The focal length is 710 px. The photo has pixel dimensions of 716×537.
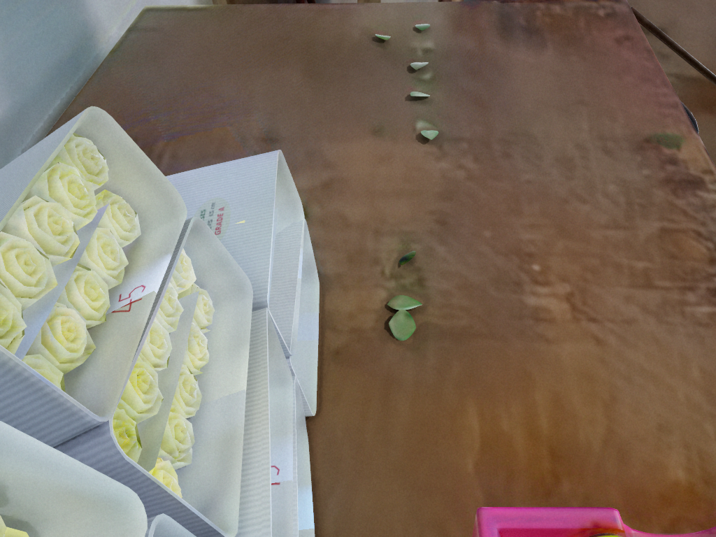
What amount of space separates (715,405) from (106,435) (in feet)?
1.766

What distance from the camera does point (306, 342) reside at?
2.279 ft

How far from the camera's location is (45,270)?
0.334m

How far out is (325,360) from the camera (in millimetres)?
686

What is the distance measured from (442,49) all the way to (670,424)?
30.50 inches

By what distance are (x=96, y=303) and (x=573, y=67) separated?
95.2cm

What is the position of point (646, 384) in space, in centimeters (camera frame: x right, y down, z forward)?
(26.4, 10.6, 65.2)

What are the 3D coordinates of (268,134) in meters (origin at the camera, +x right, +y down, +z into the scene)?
(-0.127, -0.189, 1.007)

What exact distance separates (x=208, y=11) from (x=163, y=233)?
104.5 cm

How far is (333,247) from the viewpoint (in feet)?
2.673

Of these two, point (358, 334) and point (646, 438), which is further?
point (358, 334)

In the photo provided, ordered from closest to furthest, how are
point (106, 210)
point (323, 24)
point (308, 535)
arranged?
point (106, 210)
point (308, 535)
point (323, 24)

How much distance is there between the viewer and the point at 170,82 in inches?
44.78

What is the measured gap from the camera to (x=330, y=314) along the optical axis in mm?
733

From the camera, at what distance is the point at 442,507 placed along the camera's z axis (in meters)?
0.566

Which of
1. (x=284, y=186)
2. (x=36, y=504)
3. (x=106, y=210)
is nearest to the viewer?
(x=36, y=504)

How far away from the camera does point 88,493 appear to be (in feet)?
0.903

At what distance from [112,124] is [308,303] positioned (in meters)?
0.350

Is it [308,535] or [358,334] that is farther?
[358,334]

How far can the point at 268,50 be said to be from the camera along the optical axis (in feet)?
3.984

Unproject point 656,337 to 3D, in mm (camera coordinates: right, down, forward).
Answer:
(291, 67, 695)

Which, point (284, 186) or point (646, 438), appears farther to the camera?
point (284, 186)

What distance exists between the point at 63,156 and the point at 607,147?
2.474 ft
